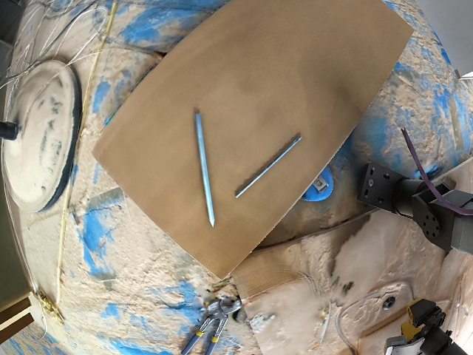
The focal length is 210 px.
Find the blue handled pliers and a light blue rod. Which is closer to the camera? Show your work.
Blue handled pliers: pixel (211, 307), depth ≈ 33.4 cm
Light blue rod: pixel (198, 118), depth ≈ 27.0 cm
Depths: 27.0 < 33.4
Closer: light blue rod
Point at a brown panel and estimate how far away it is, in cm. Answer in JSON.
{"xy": [269, 63], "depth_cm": 27.1}
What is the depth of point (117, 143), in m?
0.283
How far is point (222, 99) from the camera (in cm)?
27.5
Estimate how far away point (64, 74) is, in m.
0.321
